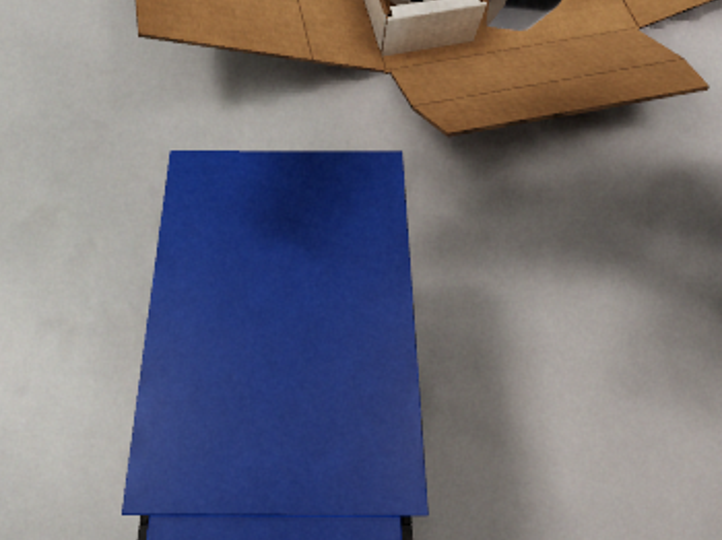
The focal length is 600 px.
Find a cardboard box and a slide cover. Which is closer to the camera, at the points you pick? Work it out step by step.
Cardboard box: pixel (450, 15), depth ~ 32.3 cm
Slide cover: pixel (248, 355), depth ~ 15.4 cm
Compare the depths: 15.4 < 32.3
Closer: slide cover
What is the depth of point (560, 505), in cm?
24.5
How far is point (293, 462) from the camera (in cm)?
14.2
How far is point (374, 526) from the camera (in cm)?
13.6
